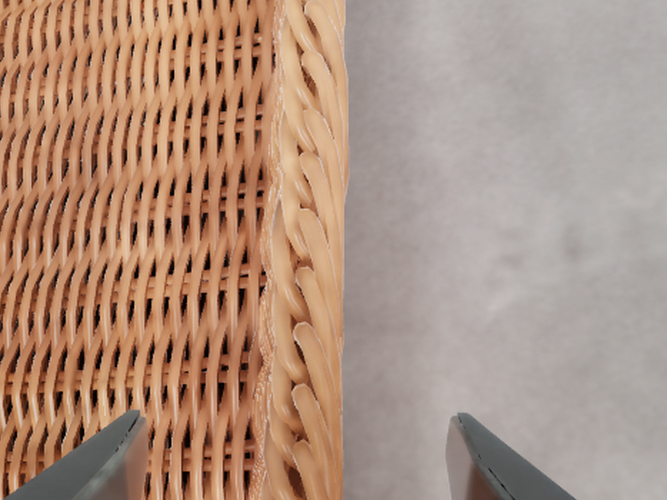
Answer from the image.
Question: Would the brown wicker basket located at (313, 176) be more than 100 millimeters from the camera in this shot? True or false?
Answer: true

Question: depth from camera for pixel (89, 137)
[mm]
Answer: Close to 226 millimeters.

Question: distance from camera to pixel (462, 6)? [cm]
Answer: It's roughly 21.7 centimeters from the lens.

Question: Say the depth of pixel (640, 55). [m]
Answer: Somewhere near 0.199 meters.

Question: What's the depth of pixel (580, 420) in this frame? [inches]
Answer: Roughly 7.1 inches from the viewpoint.

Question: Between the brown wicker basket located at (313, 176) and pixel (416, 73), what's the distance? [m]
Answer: That's roughly 0.084 meters.

